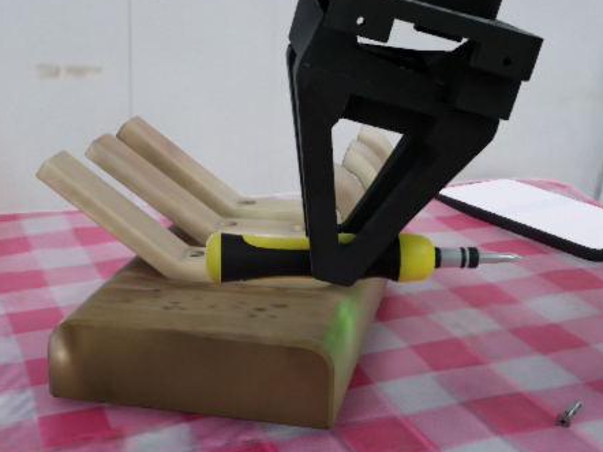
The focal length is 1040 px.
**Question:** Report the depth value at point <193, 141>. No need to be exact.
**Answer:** 29 in.

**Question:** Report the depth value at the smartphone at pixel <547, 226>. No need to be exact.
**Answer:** 27 in.

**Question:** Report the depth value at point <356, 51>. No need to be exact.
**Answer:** 13 in.

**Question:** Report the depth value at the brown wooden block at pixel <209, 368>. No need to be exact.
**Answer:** 17 in.

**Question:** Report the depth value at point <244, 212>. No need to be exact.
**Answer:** 22 in.

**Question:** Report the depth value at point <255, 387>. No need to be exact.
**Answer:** 17 in.

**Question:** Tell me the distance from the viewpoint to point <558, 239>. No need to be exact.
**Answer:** 26 in.

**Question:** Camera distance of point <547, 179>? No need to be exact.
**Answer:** 32 in.

